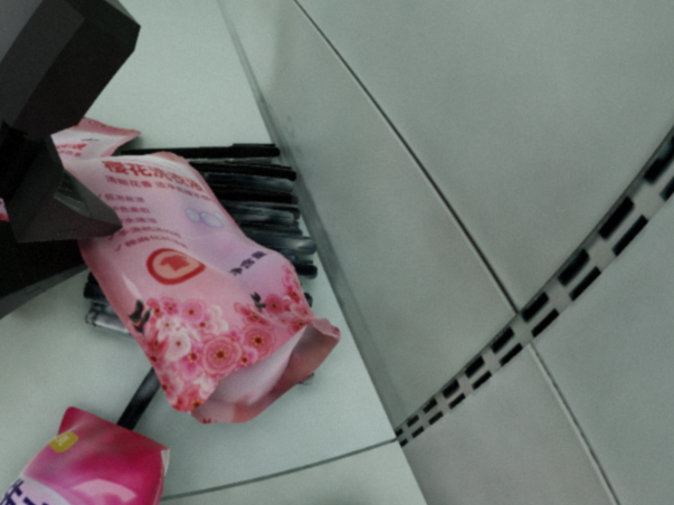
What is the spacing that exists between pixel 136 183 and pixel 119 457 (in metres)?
0.138

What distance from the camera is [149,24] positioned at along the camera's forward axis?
55.0cm

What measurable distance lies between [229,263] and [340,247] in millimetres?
114

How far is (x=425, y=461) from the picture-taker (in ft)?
0.765

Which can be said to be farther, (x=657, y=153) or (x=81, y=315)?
(x=81, y=315)

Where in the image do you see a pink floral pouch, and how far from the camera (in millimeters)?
[157,269], 168 millimeters

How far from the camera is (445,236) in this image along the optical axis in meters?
0.198

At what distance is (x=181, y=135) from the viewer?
1.301 ft

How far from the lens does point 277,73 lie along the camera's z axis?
1.292 ft

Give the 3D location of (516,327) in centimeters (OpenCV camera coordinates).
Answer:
(7.2, 3.1, 16.6)

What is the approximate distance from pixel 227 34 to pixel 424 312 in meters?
0.546

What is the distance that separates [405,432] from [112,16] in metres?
0.260

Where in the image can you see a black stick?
(243,194)

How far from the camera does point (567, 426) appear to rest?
0.458 feet

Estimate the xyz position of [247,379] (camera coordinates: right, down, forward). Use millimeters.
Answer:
(-37, 52, 174)

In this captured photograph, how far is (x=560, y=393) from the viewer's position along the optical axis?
0.143m

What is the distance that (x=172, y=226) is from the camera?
210mm

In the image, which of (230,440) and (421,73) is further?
(230,440)

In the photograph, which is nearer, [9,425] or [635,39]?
[635,39]
